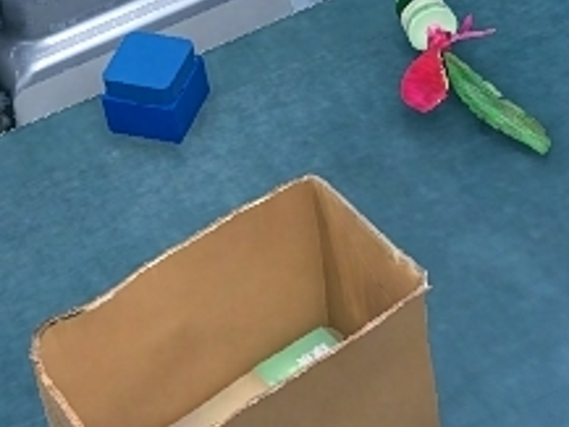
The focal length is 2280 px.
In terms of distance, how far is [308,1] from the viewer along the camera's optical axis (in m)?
2.598

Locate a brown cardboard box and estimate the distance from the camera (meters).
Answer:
(150, 370), 1.560 meters

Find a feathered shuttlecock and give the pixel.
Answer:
(426, 17)

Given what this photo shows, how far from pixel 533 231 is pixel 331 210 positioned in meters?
0.216

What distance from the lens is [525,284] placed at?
5.479 feet

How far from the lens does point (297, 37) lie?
189.1cm

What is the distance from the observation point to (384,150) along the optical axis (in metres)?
1.785

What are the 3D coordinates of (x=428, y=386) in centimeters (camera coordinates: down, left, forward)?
(11.6, -9.6, 154.0)

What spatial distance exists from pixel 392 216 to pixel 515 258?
104mm

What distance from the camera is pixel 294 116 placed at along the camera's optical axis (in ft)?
5.989

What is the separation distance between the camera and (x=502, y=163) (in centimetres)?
175.8

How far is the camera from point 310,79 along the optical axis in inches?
72.95

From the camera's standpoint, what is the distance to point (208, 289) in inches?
61.24

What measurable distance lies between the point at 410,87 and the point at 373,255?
291 millimetres

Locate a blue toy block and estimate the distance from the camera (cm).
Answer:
[142,64], 180.7 cm

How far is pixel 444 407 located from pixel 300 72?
0.374 metres

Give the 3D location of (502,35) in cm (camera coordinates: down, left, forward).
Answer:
(-14.5, -17.6, 185.9)
